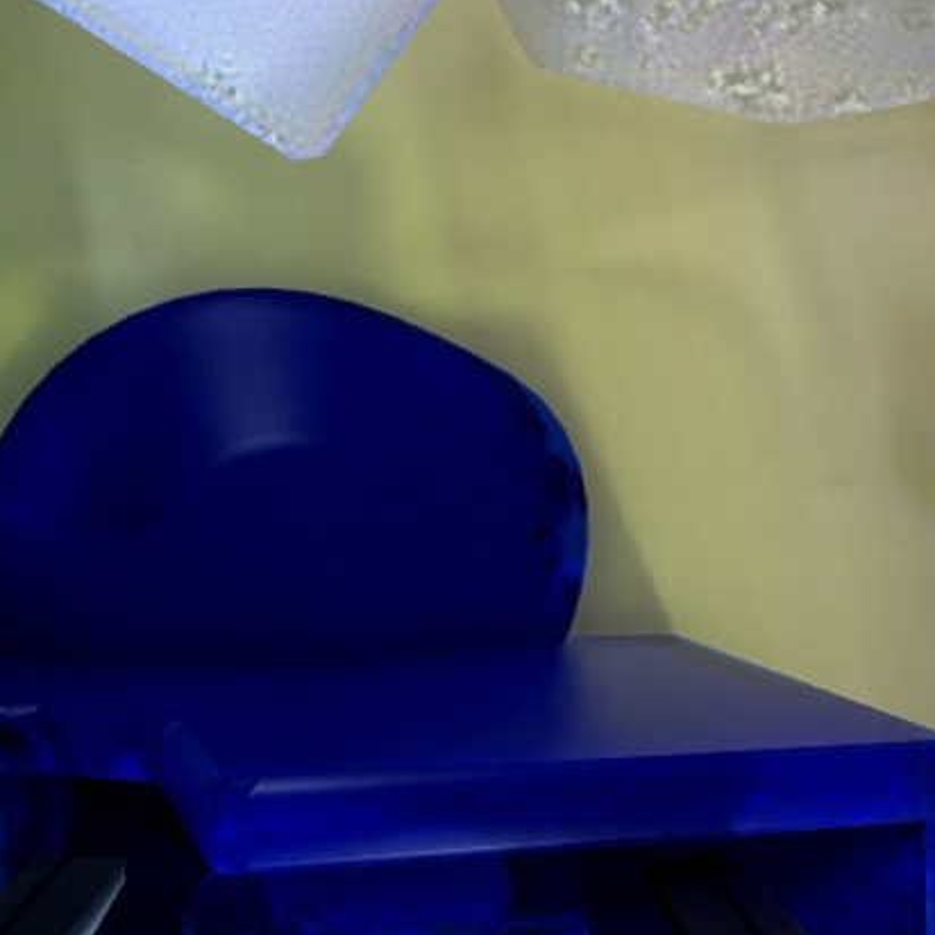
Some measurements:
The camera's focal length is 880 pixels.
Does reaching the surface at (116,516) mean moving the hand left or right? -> left
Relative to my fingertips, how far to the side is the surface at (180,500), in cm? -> 4.0 centimetres left
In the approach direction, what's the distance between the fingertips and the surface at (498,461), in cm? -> about 4.8 centimetres
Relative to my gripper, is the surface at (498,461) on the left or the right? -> right
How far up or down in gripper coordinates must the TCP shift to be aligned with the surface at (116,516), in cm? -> 5.9 centimetres up
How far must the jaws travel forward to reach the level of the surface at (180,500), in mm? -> about 23 millimetres
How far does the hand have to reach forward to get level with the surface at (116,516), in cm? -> about 2.4 centimetres
